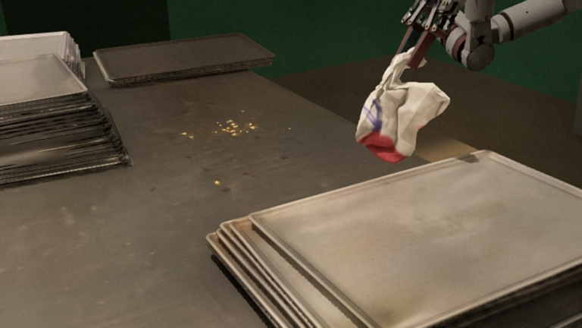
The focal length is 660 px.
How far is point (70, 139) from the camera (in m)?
1.23
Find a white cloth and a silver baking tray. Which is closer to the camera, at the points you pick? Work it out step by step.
White cloth: pixel (393, 118), depth ≈ 109.8 cm
Silver baking tray: pixel (438, 231), depth ≈ 90.3 cm
Depths: 90.3 < 109.8
Closer to the camera: silver baking tray
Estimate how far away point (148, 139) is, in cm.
141.4
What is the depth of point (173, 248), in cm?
100.1
